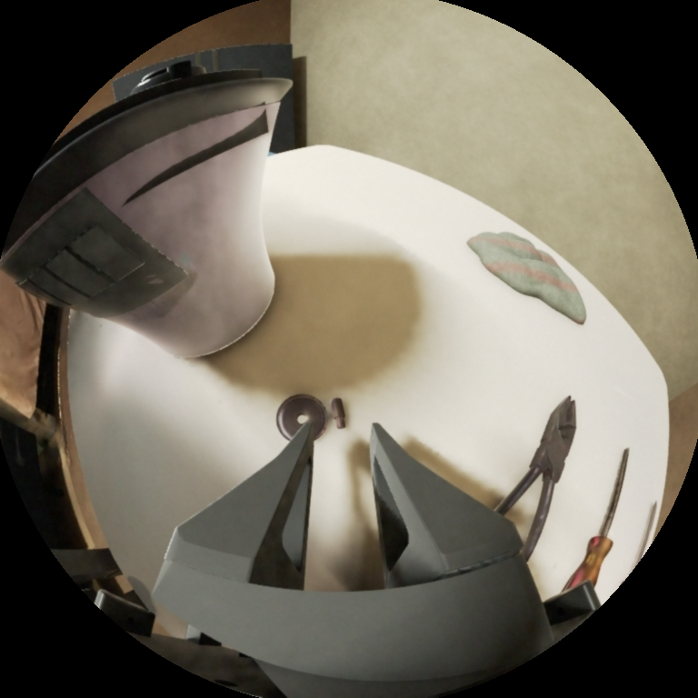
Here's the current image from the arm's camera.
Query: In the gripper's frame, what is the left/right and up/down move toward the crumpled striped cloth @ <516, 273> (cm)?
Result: Go 18 centimeters to the right and 6 centimeters up.
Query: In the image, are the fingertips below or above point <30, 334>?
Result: The fingertips appear below point <30, 334> in the image.
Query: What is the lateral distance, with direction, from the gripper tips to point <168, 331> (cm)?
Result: That's 10 centimeters to the left.
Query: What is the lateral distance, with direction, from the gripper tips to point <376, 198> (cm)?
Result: That's 5 centimeters to the right.
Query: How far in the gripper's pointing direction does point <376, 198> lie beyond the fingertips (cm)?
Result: Point <376, 198> is 27 centimeters ahead.
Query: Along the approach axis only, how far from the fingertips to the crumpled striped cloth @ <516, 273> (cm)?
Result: Close to 13 centimeters.
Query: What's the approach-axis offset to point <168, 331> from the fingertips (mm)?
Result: Point <168, 331>: 27 millimeters.
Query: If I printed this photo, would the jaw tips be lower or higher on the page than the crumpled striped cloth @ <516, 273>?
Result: In the photo, the jaw tips appear lower than the crumpled striped cloth @ <516, 273>.
